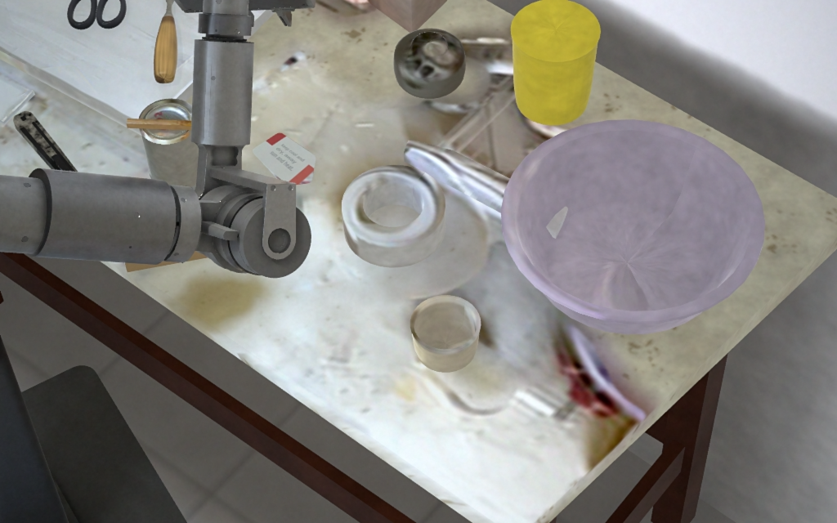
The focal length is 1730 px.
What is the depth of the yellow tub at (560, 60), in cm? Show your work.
True size: about 9.8 cm
Opposite edges: (513, 62), (594, 62)
Size in the image = 594 - 513 = 81 px
Distance = focal length * true size / size in the image = 1730 * 9.8 / 81 = 209.3 cm
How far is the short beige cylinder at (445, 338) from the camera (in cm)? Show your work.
True size: about 8.6 cm
Opposite edges: (445, 295), (445, 372)
Size in the image = 372 - 295 = 77 px
Distance = focal length * true size / size in the image = 1730 * 8.6 / 77 = 193.2 cm
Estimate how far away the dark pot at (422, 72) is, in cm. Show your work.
True size: about 9.1 cm
Opposite edges: (393, 63), (465, 63)
Size in the image = 465 - 393 = 72 px
Distance = focal length * true size / size in the image = 1730 * 9.1 / 72 = 218.7 cm
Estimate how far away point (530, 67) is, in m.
2.067
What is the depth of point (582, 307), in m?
1.855
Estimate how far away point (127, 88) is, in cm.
213.5
